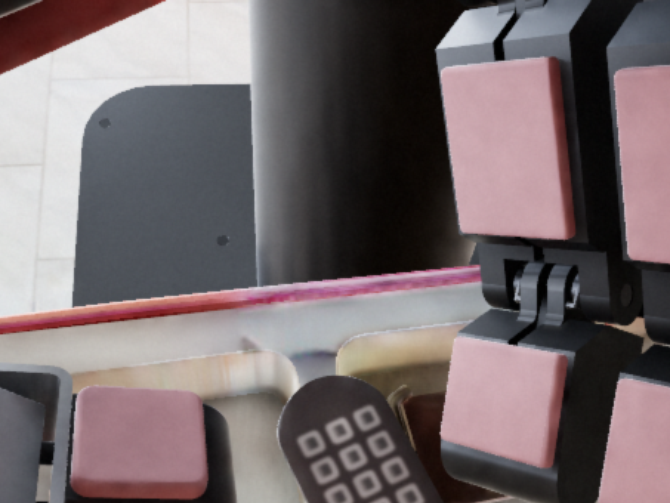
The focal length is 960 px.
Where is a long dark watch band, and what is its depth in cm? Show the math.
Location: (337, 484)
Edge pixels: (304, 500), (410, 442)
Span in pixels = sqrt((410 - 304)**2 + (500 - 442)**2) = 121 px
Actual span ~ 2.4 cm
Depth = focal length * actual span / span in pixels = 960 * 2.4 / 121 = 19.0 cm
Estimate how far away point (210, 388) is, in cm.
21.5
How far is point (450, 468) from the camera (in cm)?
17.5
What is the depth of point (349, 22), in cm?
44.3
